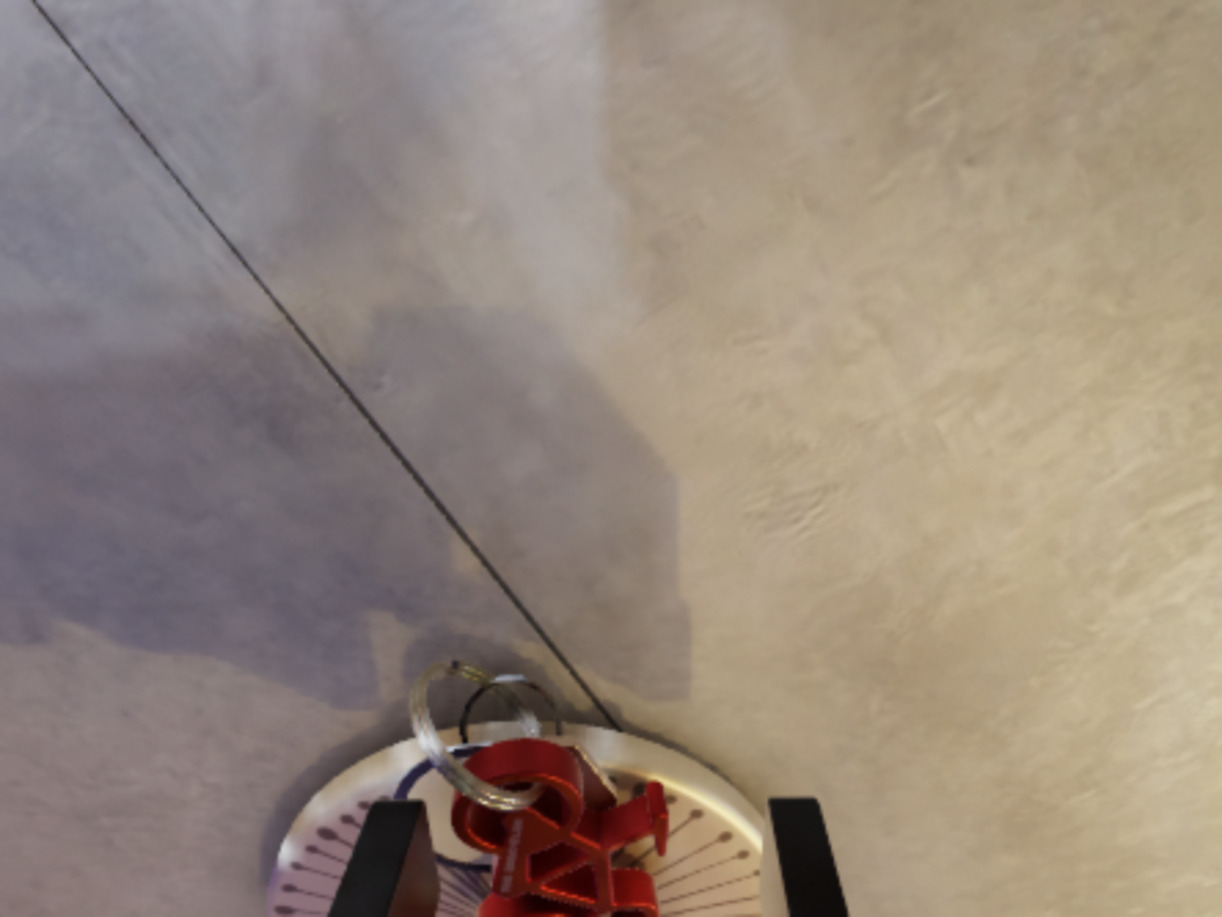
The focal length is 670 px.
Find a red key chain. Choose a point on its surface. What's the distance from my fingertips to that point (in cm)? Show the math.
Where the fingertips would meet: at (599, 824), depth ~ 9.9 cm
Red key chain: at (477, 788), depth ~ 9.1 cm
Ahead = object depth - fingertip depth = 9.1 - 9.9 = -0.8 cm
Right of the fingertips ~ -1.6 cm
Down from the fingertips ~ -1.0 cm
Distance = sqrt(ahead**2 + right**2 + down**2) = sqrt((-0.8)**2 + (-1.6)**2 + (-1.0)**2) = 2.0 cm
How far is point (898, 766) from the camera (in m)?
0.129
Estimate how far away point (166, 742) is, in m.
0.121
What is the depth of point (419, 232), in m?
0.087
